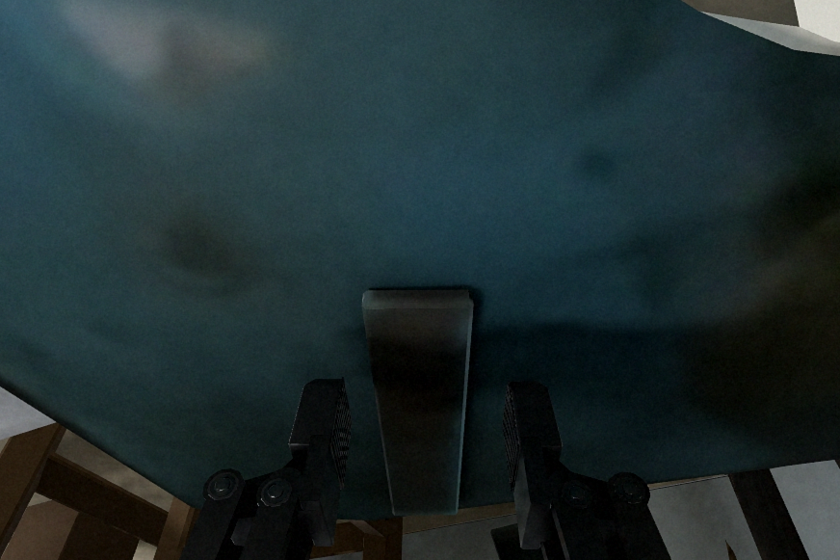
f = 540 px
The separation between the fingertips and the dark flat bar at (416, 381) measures 19mm.
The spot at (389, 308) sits 124mm from the camera.
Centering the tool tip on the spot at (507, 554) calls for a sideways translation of 35mm to the right.
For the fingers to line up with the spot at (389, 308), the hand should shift 9mm to the left.
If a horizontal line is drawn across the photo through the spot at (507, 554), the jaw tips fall above it.
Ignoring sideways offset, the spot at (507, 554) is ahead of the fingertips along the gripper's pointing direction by 23mm.
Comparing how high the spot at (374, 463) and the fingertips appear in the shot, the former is lower.
